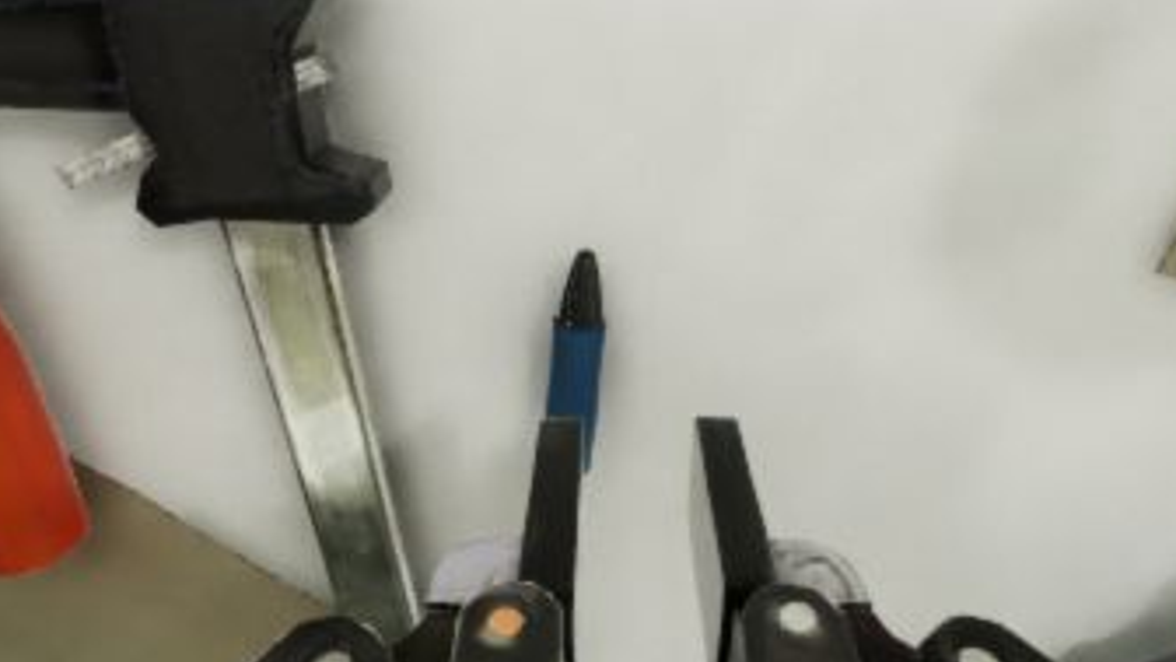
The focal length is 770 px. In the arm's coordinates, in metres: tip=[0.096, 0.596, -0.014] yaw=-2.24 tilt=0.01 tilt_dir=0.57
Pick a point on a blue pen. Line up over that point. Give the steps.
Blue pen: pixel (586, 338)
Where the gripper would land: (631, 338)
Error right in the image ≈ -0.009 m
Error up in the image ≈ 0.007 m
Image right, in the arm's axes = (cos(yaw), sin(yaw)) = (cos(-2.24), sin(-2.24)) = (-0.620, -0.784)
Image up, in the arm's axes = (-sin(yaw), cos(yaw)) = (0.784, -0.620)
Move = error right × image right + error up × image up = -0.009 × (-0.620, -0.784) + 0.007 × (0.784, -0.620) = (0.011, 0.003) m
Target = tip + move = (0.096, 0.596) + (0.011, 0.003) = (0.107, 0.599) m
Length of the move = √(0.011² + 0.003²) = 0.011 m
Lined up before the move (within 0.02 m)? 0.011 < 0.02, so yes
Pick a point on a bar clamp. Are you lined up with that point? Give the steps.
Bar clamp: pixel (197, 103)
Where the gripper would land: (631, 338)
Error right in the image ≈ -0.075 m
Error up in the image ≈ 0.055 m
Image right, in the arm's axes = (cos(yaw), sin(yaw)) = (cos(-2.24), sin(-2.24)) = (-0.620, -0.784)
Image up, in the arm's axes = (-sin(yaw), cos(yaw)) = (0.784, -0.620)
Move = error right × image right + error up × image up = -0.075 × (-0.620, -0.784) + 0.055 × (0.784, -0.620) = (0.090, 0.025) m
Target = tip + move = (0.096, 0.596) + (0.090, 0.025) = (0.186, 0.621) m
Length of the move = √(0.090² + 0.025²) = 0.093 m
Lined up (within 0.02 m)? 0.093 ≥ 0.02, so no
